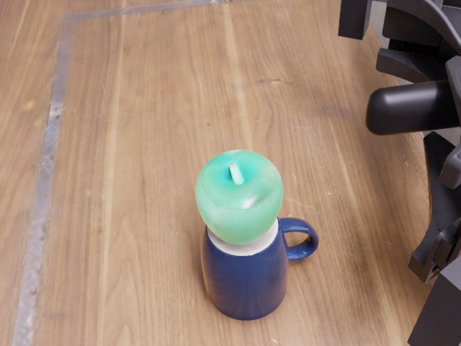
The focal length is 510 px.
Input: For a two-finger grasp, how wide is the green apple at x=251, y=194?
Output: 70 millimeters
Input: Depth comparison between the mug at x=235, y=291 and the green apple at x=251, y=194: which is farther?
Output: The mug
